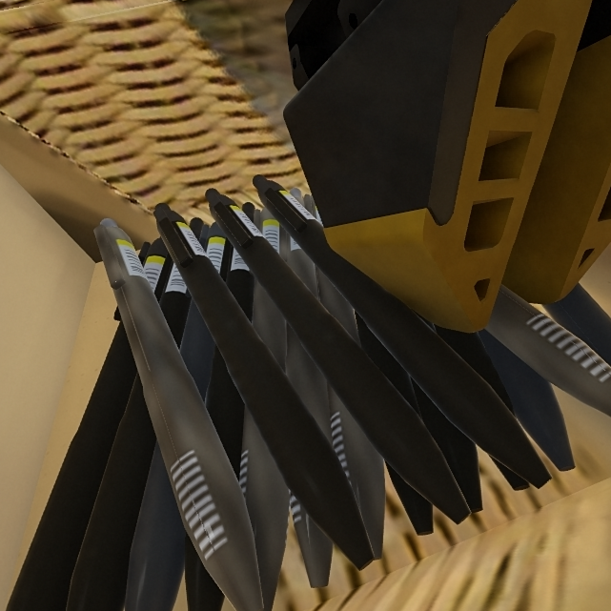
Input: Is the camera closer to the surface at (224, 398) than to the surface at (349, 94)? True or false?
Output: False.
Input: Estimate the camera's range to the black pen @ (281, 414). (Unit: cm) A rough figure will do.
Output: From the look of it, the black pen @ (281, 414) is 7 cm from the camera.
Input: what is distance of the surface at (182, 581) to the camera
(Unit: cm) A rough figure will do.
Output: The photo places the surface at (182, 581) at a depth of 7 cm.
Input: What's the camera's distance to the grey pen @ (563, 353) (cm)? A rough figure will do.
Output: The camera is separated from the grey pen @ (563, 353) by 7 cm.
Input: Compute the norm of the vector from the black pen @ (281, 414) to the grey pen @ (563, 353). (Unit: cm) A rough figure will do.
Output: From the black pen @ (281, 414) to the grey pen @ (563, 353) it is 6 cm.
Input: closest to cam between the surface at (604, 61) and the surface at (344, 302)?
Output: Measured from the camera, the closer of the surface at (604, 61) and the surface at (344, 302) is the surface at (604, 61).
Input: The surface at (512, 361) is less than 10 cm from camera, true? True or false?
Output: True.
